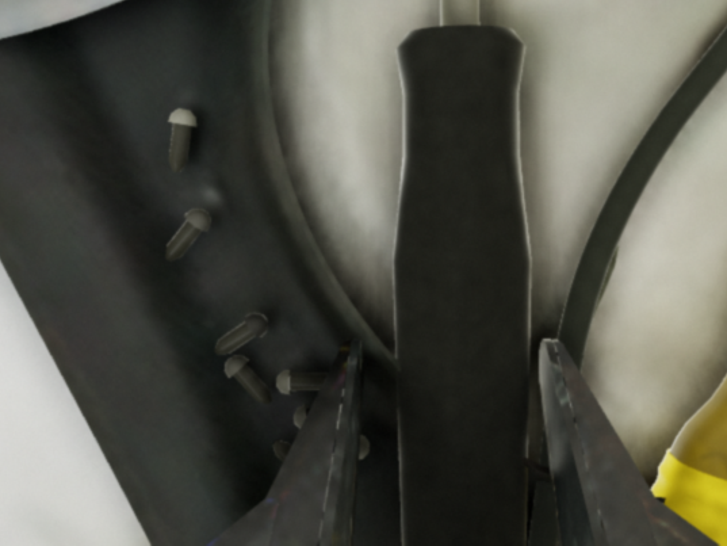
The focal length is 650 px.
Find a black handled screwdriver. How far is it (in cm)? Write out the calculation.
Position in the image: (455, 355)
Endpoints: (392, 253), (530, 253)
Size in pixels = 530 - 392 = 138 px
Real size: about 1.8 cm
Depth = focal length * real size / size in pixels = 650 * 1.8 / 138 = 8.5 cm
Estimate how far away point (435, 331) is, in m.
0.09
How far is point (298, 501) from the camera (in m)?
0.07
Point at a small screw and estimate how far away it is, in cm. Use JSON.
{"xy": [294, 380], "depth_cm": 10.0}
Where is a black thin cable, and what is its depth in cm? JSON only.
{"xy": [590, 274], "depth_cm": 9.7}
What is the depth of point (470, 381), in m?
0.09
